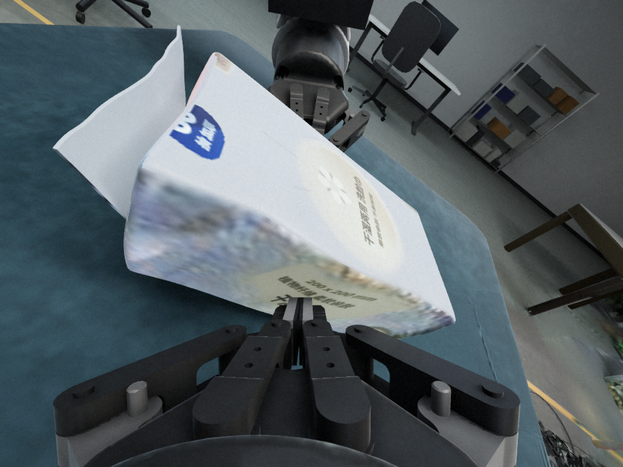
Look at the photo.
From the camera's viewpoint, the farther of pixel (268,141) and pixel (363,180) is pixel (363,180).
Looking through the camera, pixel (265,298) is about 16.4cm away.
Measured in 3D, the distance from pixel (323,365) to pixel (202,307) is 14.6cm.
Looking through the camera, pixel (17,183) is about 18.1cm away.
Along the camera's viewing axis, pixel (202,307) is 19.4cm out.
